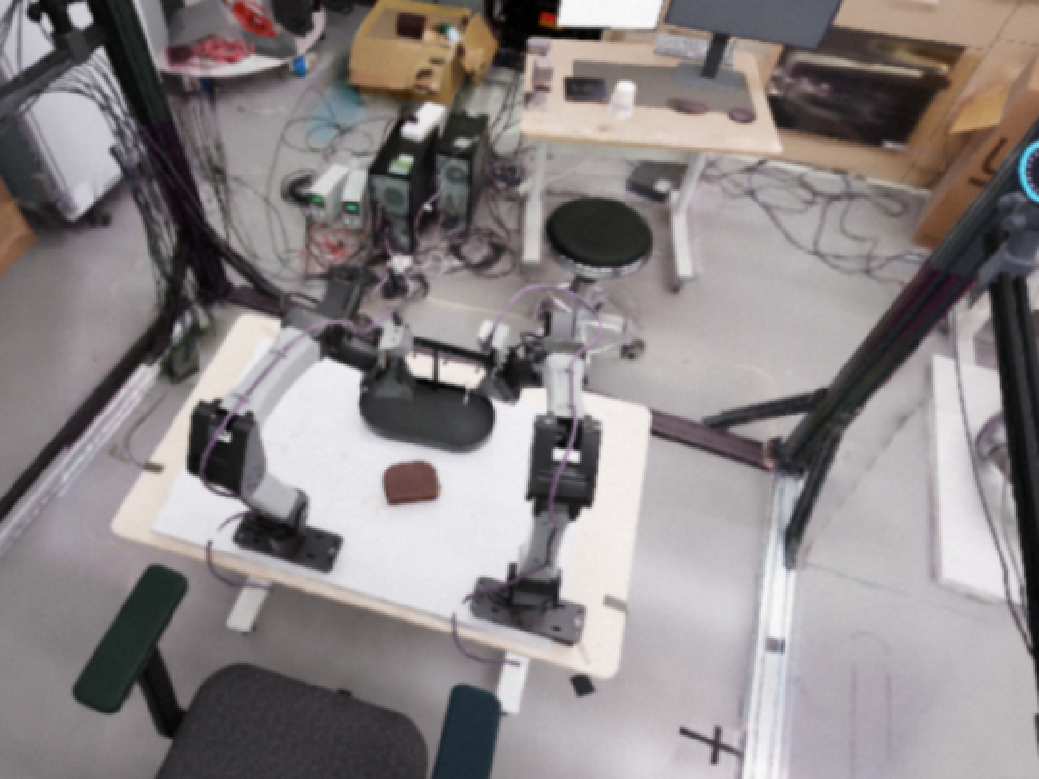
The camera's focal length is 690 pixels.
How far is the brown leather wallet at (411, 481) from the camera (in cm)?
136.8
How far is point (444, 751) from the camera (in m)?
1.08
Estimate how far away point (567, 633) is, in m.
1.20
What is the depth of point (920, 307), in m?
1.59
